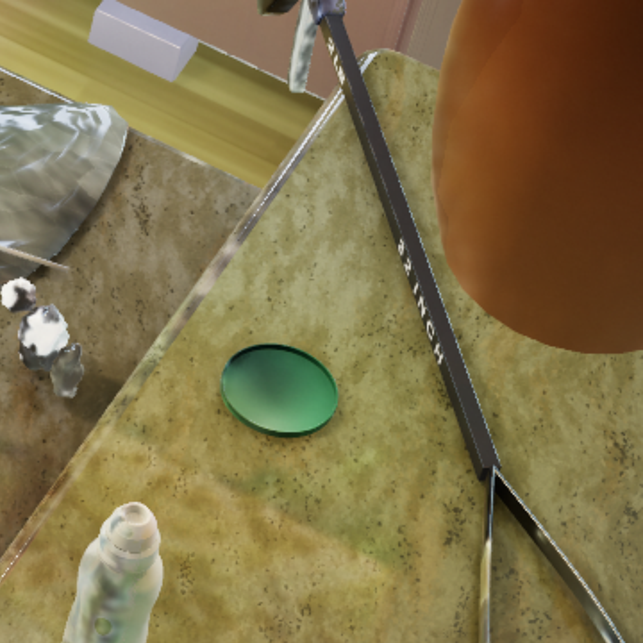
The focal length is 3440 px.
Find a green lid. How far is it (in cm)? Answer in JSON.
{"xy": [277, 408], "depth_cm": 247.1}
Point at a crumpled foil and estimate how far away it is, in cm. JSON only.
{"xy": [38, 331], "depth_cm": 263.3}
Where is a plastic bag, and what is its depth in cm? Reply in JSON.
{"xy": [6, 183], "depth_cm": 279.5}
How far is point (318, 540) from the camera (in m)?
2.396
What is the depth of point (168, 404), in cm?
246.0
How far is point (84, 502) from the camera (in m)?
2.386
